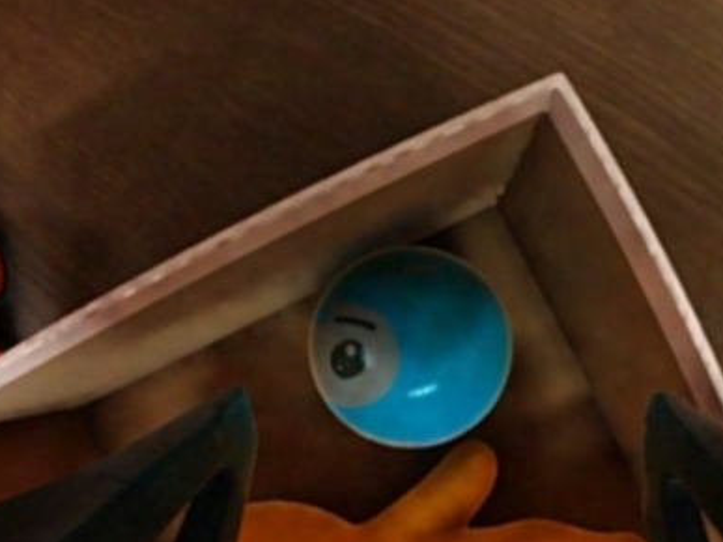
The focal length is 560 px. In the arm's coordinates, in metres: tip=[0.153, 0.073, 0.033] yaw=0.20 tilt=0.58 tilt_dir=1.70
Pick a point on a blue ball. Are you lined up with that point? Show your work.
Blue ball: at (415, 367)
Where the gripper would land: (438, 405)
Offset right in the picture ≈ -0.006 m
Offset up in the picture ≈ 0.009 m
Picture right, in the arm's axes = (cos(yaw), sin(yaw)) = (cos(0.20), sin(0.20)) = (0.980, 0.199)
Picture up, in the arm's axes = (-sin(yaw), cos(yaw)) = (-0.199, 0.980)
Move = offset right · picture right + offset up · picture up = -0.006 · (0.980, 0.199) + 0.009 · (-0.199, 0.980) = (-0.008, 0.008) m
New position = tip + move = (0.153, 0.073) + (-0.008, 0.008) = (0.145, 0.081) m
Distance to move = √((-0.008)² + 0.008²) = 0.011 m
Lined up (within 0.02 m)? 0.011 < 0.02, so yes
